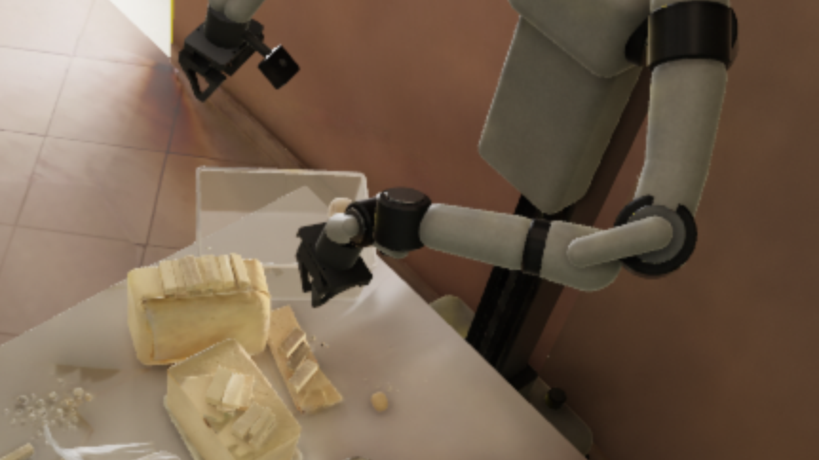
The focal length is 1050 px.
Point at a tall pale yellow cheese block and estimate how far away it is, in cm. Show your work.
Pixel: (183, 331)
Edges: (127, 317), (269, 306)
Apparent size = sqrt((269 - 127)^2 + (317 - 306)^2) = 142 px
Physical size: about 20.1 cm
Distance = focal length * physical size / apparent size = 1050 * 20.1 / 142 = 148.6 cm
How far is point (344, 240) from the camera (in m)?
1.300
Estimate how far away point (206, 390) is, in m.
1.385
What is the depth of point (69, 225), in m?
2.617
